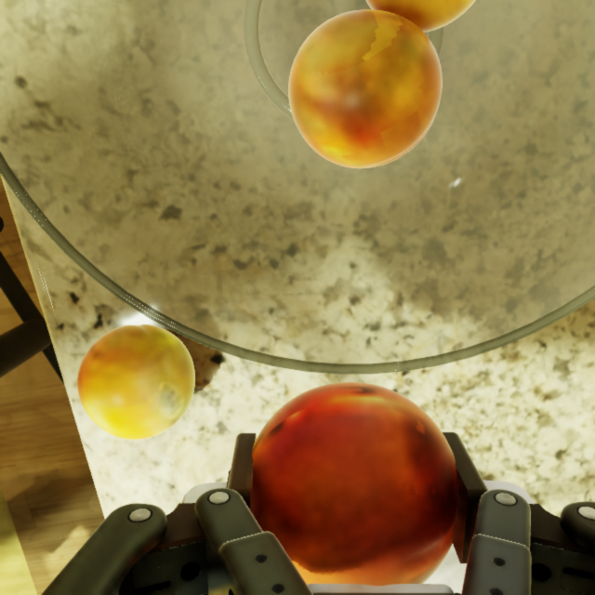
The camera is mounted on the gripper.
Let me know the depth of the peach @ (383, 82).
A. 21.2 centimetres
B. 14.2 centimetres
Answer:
A.
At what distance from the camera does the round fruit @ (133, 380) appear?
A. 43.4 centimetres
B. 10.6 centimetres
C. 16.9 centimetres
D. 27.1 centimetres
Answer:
D.
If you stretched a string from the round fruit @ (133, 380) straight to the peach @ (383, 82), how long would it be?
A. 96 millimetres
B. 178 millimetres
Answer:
B.
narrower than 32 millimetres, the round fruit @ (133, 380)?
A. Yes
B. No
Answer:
B.
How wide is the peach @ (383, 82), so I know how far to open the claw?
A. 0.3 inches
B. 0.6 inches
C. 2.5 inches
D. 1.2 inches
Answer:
C.
